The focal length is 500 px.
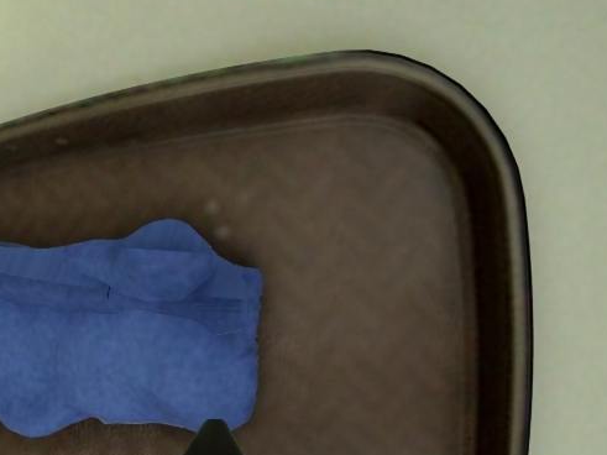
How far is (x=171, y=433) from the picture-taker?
187 mm

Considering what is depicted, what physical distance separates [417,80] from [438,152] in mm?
30

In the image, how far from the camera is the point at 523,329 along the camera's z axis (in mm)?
156

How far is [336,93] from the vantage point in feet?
0.583

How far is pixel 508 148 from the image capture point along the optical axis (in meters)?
0.161

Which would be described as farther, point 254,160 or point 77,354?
point 254,160

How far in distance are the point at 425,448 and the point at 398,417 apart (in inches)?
0.68

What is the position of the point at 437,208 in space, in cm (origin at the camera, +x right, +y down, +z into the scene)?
(5.0, -0.8, 18.2)

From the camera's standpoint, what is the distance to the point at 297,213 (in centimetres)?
18.7

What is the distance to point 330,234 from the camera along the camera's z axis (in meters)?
0.185

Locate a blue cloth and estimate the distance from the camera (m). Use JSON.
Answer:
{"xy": [147, 334], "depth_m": 0.163}

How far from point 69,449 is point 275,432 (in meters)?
0.098

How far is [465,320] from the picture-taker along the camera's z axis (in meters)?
0.177

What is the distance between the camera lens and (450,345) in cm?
17.8

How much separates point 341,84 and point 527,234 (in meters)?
0.082

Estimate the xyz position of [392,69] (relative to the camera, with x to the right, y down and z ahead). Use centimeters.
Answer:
(3.2, -5.5, 16.7)
